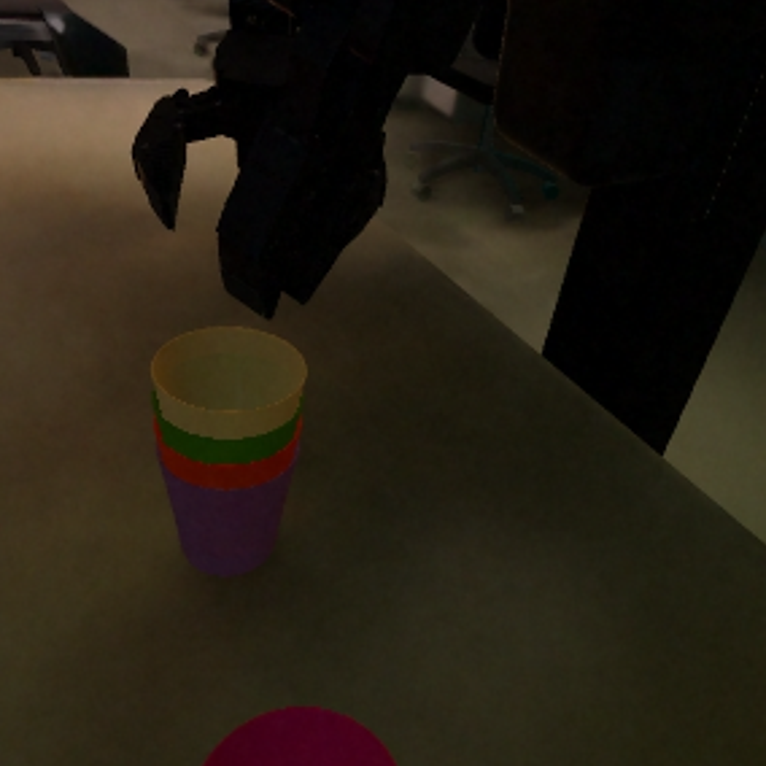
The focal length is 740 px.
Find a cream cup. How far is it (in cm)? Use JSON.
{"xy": [219, 389], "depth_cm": 42.6}
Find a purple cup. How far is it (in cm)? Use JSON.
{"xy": [238, 543], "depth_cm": 41.6}
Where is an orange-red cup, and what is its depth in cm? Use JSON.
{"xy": [262, 467], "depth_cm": 38.2}
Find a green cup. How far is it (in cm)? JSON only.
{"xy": [225, 449], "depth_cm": 36.4}
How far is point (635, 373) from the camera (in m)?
0.93
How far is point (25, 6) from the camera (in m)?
1.39
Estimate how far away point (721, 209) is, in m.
0.82
